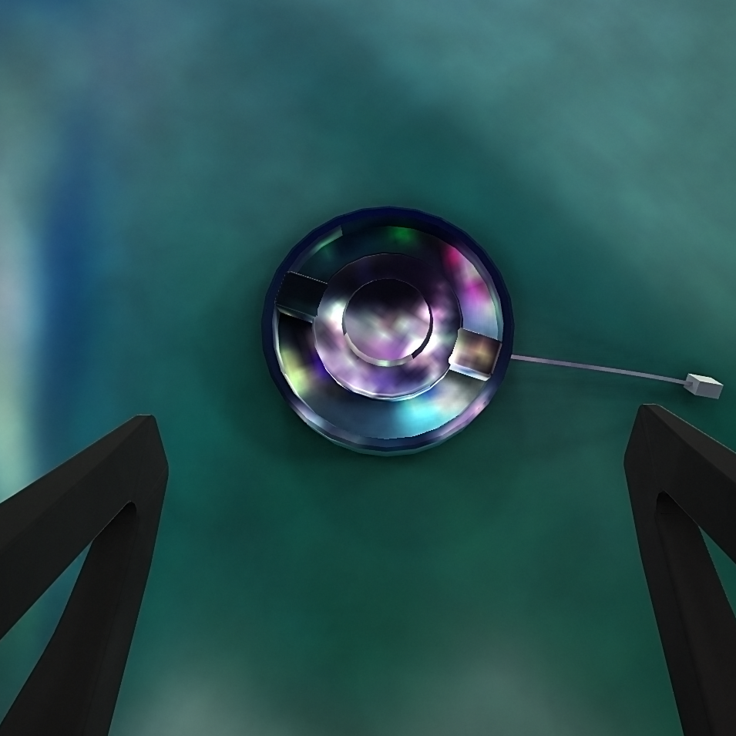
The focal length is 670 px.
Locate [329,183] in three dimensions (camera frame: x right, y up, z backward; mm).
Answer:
(-11, 55, -199)

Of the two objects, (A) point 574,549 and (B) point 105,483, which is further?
(A) point 574,549

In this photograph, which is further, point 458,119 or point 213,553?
point 458,119

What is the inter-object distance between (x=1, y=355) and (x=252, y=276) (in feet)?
0.242

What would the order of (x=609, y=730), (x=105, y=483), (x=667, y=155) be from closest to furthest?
(x=105, y=483) < (x=609, y=730) < (x=667, y=155)

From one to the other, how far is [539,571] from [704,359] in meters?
0.076

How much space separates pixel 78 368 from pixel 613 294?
0.153 metres

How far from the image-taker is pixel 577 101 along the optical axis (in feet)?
0.662

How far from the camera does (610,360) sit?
185 millimetres

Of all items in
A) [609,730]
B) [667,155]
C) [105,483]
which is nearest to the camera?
[105,483]

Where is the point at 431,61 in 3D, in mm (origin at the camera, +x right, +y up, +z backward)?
(20, 96, -206)

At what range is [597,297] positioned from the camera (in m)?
0.189

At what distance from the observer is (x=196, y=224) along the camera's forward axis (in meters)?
0.198

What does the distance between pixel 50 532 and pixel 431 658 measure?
4.64 inches

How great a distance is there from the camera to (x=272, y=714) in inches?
6.71

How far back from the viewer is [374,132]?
0.663 feet

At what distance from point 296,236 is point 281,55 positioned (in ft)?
0.200

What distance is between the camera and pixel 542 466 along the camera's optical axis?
18.0 cm

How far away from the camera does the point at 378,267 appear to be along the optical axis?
0.566 feet

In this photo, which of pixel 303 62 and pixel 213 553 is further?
pixel 303 62

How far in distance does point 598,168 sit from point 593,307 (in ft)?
0.143

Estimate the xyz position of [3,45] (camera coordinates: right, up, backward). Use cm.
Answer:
(-11.5, 10.2, -21.3)

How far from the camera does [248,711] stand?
17.1 cm
